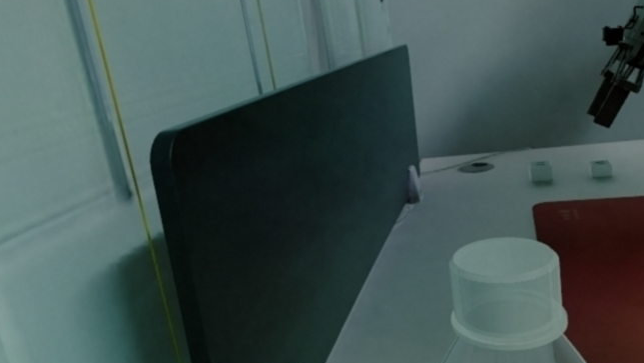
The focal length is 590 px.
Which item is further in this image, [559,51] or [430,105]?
[430,105]

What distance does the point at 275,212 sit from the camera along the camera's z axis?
42.5cm

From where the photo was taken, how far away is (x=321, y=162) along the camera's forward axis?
0.536m

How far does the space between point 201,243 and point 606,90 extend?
745 millimetres

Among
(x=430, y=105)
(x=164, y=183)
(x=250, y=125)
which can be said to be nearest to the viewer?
(x=164, y=183)

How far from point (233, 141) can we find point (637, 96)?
1.131 metres

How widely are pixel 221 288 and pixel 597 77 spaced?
3.729 feet

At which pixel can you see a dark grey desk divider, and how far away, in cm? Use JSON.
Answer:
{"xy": [254, 226], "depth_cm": 38.9}

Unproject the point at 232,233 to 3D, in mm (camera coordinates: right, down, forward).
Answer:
(-54, 31, 358)

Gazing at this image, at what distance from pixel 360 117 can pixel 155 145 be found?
416 millimetres

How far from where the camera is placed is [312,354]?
1.591ft

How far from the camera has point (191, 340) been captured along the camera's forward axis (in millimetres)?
323

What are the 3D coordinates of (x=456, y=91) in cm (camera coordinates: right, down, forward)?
(30.6, -20.4, 131.8)

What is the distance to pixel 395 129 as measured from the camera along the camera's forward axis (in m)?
0.888

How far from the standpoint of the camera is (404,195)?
0.930m

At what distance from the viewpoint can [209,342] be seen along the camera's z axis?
324 mm

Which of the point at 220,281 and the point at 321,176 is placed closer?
the point at 220,281

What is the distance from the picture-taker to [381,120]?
0.799m
